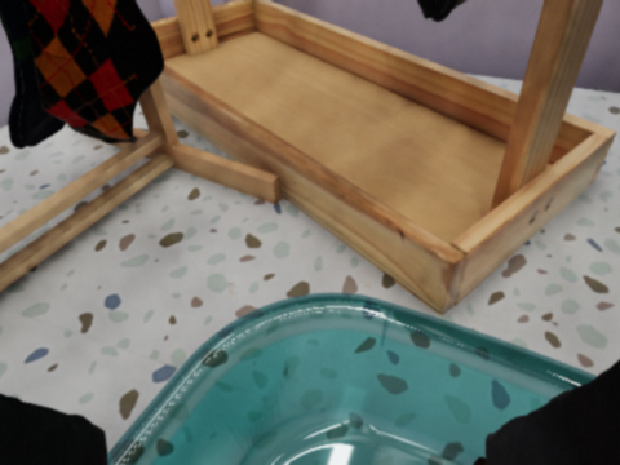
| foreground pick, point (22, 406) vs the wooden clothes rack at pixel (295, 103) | Point (22, 406) |
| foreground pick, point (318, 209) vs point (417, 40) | Point (318, 209) |
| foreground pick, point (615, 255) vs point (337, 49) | Point (615, 255) |
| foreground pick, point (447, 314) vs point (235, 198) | Point (447, 314) |
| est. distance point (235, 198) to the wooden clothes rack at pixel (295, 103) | 7.0 inches |
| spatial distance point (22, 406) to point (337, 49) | 23.4 inches |
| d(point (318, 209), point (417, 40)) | 16.0 inches |
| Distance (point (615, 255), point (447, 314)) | 6.2 inches |
